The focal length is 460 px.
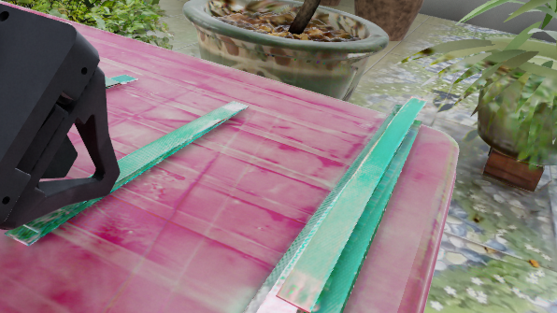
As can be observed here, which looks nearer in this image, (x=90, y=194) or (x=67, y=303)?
(x=67, y=303)

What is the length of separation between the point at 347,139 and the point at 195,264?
0.178 m

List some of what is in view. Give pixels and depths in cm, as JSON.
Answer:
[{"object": "long green strip", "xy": [305, 292], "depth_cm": 18.9}]

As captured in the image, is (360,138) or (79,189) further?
(360,138)

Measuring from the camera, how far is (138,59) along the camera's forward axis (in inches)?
17.56

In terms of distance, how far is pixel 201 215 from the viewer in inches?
9.58

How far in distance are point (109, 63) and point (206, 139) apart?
0.168 m

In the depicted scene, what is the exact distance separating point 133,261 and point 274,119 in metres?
0.187

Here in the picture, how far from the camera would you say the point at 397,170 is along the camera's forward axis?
30.7 centimetres

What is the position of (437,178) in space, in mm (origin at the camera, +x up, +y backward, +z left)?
(-15, -315, -109)

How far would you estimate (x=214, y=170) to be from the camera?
285 mm

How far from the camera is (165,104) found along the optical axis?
1.188 feet

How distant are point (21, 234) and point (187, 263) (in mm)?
76

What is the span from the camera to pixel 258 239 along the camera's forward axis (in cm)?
23.2

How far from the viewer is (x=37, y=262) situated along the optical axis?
7.82 inches

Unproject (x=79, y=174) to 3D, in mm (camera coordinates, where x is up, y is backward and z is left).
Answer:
(-10, -261, 112)

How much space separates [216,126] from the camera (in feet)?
1.097

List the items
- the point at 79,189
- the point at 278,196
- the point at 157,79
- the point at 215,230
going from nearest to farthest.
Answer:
the point at 79,189, the point at 215,230, the point at 278,196, the point at 157,79
